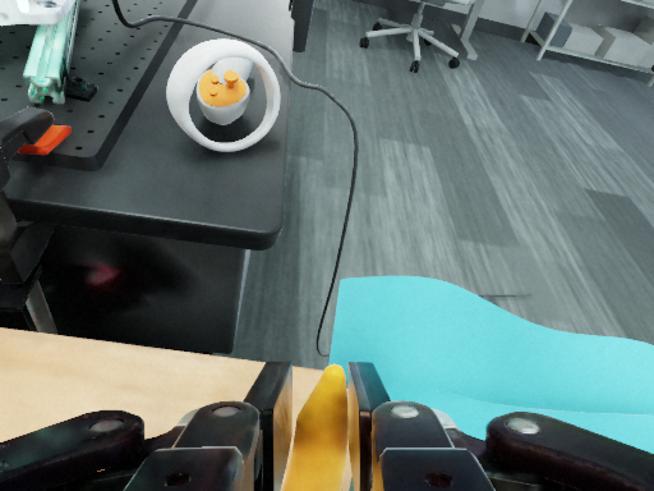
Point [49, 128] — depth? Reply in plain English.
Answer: The estimated depth of point [49, 128] from the camera is 13.4 inches.
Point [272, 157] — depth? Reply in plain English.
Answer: The estimated depth of point [272, 157] from the camera is 16.3 inches.
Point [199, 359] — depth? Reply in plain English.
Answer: The estimated depth of point [199, 359] from the camera is 9.9 inches.
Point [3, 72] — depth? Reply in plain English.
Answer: The estimated depth of point [3, 72] from the camera is 15.6 inches.
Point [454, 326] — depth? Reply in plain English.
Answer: The estimated depth of point [454, 326] from the camera is 6.1 inches.
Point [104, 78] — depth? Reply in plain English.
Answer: The estimated depth of point [104, 78] from the camera is 16.8 inches.
